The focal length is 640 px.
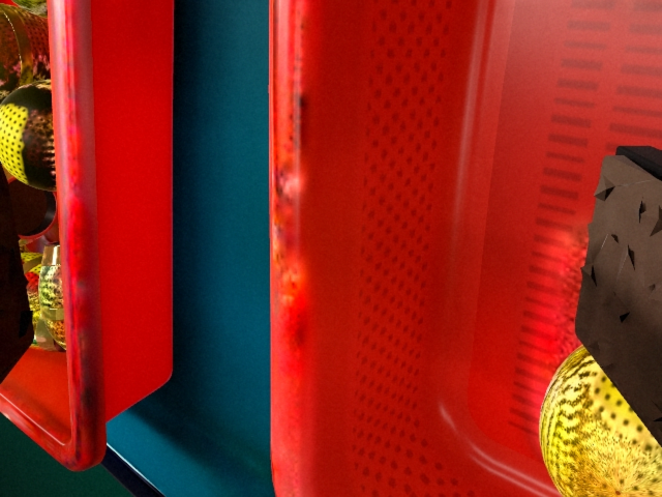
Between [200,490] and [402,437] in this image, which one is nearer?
[402,437]

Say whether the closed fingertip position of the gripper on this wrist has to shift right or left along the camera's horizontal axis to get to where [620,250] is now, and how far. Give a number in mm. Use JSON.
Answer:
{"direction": "right", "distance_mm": 36}

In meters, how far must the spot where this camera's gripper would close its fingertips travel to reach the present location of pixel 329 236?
0.101

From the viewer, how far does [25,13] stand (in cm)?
33.0

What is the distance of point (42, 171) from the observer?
0.297m

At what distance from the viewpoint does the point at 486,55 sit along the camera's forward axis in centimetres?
20.6

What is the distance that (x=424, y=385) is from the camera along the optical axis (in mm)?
242

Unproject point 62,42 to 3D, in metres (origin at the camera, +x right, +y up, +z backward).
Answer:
(-0.101, 0.078, -0.242)

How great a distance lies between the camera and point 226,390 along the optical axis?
338 millimetres

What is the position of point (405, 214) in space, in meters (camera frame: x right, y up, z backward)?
(0.024, 0.011, -0.205)

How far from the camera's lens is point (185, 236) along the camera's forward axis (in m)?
0.332

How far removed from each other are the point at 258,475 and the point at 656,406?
11.79 inches

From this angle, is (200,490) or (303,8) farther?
(200,490)

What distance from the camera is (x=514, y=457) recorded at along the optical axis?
23.6 centimetres

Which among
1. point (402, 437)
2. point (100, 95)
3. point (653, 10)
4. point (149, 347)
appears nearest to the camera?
point (653, 10)

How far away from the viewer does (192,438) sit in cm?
36.6

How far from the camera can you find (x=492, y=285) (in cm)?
22.5

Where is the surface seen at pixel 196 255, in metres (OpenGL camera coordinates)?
(-0.070, -0.003, -0.330)

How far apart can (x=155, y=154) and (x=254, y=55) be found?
2.88 inches

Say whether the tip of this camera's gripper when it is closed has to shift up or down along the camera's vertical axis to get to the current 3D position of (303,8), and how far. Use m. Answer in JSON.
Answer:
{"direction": "up", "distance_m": 0.058}

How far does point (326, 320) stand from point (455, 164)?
0.072m

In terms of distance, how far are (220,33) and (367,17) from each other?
0.137 meters

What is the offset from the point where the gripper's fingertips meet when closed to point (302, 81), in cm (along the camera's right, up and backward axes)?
(-0.4, 4.2, -7.9)

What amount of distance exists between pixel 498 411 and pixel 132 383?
0.631 ft

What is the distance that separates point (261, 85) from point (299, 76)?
0.410ft

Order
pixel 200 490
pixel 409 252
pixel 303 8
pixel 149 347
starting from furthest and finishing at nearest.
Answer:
1. pixel 200 490
2. pixel 149 347
3. pixel 409 252
4. pixel 303 8
